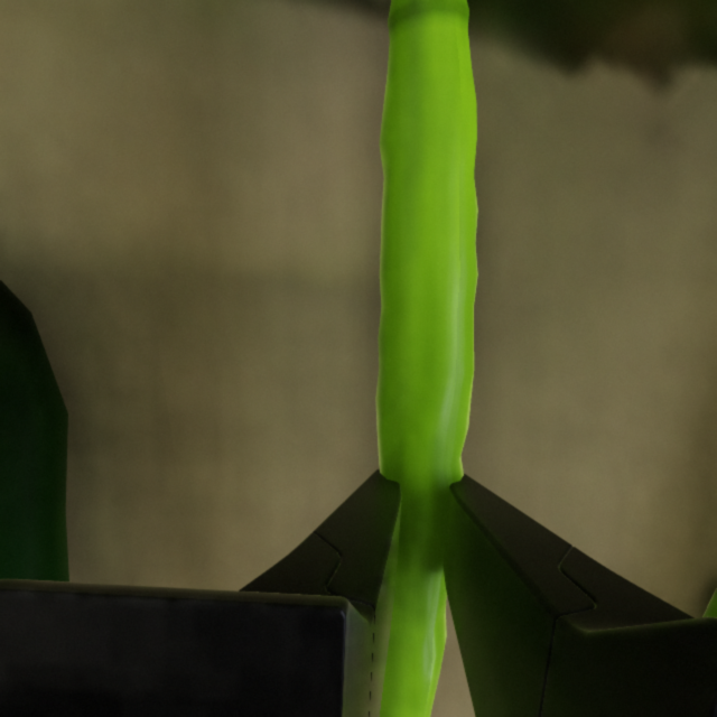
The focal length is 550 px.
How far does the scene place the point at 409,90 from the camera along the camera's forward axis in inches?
3.46

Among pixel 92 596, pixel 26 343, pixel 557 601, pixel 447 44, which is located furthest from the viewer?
pixel 26 343

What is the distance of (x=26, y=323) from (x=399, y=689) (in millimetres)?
104

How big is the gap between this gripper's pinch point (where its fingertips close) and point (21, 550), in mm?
81

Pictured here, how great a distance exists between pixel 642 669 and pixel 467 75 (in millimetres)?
84

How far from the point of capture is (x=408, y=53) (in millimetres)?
88

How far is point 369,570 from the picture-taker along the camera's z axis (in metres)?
0.064

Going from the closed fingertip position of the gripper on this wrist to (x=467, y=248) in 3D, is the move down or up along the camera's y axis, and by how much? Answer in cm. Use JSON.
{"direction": "up", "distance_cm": 4.6}

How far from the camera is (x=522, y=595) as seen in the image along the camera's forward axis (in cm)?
6.4

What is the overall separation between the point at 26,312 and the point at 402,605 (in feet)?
0.314

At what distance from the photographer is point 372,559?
0.219 ft

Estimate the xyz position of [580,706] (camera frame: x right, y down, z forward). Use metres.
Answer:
(0.021, 0.032, 0.051)

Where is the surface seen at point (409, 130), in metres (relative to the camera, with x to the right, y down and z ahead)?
(0.008, -0.036, 0.089)

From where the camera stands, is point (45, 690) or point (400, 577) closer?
point (45, 690)

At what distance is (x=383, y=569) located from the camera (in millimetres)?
65

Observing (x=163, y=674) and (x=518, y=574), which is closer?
(x=163, y=674)

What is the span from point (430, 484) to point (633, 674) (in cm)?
5.4

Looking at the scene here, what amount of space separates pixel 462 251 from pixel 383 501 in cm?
4.2

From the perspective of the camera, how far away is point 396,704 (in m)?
0.105

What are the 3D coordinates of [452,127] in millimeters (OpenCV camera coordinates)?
(15, -37, 88)

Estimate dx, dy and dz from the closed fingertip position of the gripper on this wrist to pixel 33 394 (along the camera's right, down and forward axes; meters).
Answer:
(-0.077, -0.020, 0.004)

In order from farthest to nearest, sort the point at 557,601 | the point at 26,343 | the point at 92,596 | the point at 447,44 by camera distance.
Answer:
the point at 26,343 > the point at 447,44 > the point at 557,601 > the point at 92,596

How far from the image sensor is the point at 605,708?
0.155 ft

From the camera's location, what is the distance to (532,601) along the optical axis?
6.2 cm

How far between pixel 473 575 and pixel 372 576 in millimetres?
26

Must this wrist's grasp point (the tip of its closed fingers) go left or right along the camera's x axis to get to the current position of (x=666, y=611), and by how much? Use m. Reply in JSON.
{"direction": "right", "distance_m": 0.021}

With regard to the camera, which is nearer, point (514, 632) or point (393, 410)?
point (514, 632)
